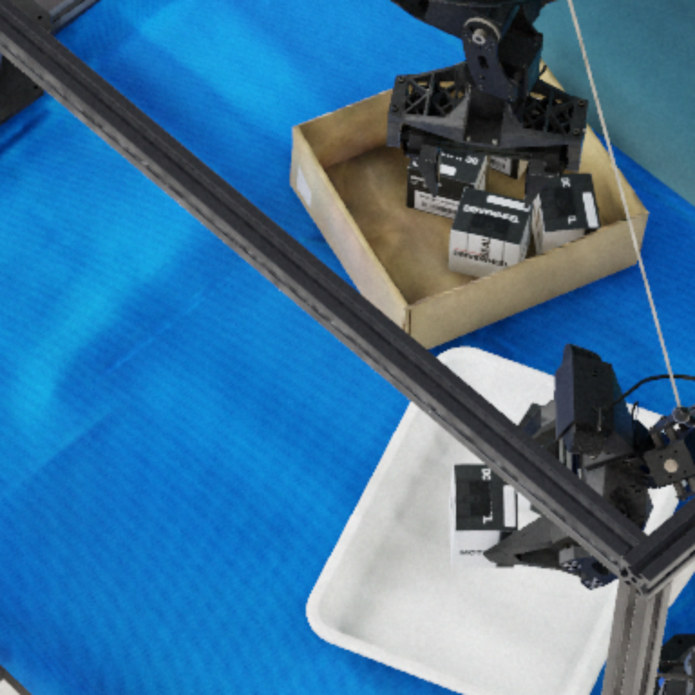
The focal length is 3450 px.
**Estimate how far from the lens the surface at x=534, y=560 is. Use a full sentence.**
In camera coordinates, the surface at x=534, y=560 has a depth of 2.54m.

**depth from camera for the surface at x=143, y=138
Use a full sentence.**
The scene depth at the surface at x=143, y=138 is 1.89m.

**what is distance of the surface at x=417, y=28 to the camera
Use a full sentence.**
Seen from the camera, the surface at x=417, y=28 lies at a depth of 3.00m.

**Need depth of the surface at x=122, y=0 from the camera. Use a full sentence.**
The scene depth at the surface at x=122, y=0 is 2.99m.

